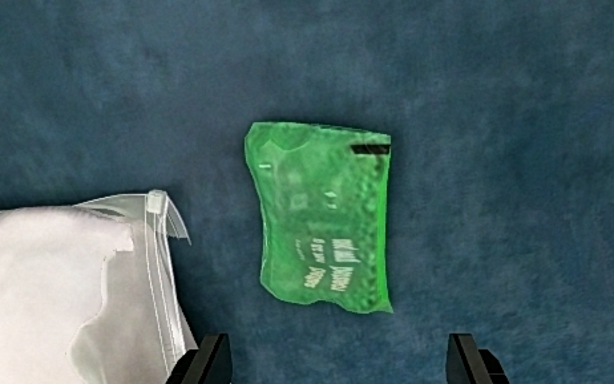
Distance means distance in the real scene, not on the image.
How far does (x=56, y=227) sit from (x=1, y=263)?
0.026 metres

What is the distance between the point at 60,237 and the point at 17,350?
5.8 cm

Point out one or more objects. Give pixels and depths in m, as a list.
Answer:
- white plastic bag [134,346]: 0.188 m
- green sachet [310,257]: 0.189 m

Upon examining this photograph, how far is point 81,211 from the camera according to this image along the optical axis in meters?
0.192

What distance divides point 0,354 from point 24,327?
0.072ft

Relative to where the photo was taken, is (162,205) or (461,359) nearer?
(461,359)

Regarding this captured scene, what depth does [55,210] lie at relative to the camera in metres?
0.190

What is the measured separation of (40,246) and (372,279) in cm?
15.1

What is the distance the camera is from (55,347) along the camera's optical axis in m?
0.189

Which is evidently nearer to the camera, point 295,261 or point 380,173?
point 380,173

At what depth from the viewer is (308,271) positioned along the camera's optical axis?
19.3 centimetres

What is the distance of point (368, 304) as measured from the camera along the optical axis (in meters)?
0.196

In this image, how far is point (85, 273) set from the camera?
18.3 centimetres

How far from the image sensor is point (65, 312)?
0.600 feet

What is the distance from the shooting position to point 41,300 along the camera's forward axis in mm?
186

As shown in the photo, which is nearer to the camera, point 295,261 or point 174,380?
point 174,380

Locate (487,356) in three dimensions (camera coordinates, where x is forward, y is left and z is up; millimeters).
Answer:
(125, -62, -55)

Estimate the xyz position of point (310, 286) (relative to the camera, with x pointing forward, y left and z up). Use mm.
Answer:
(196, -4, -47)
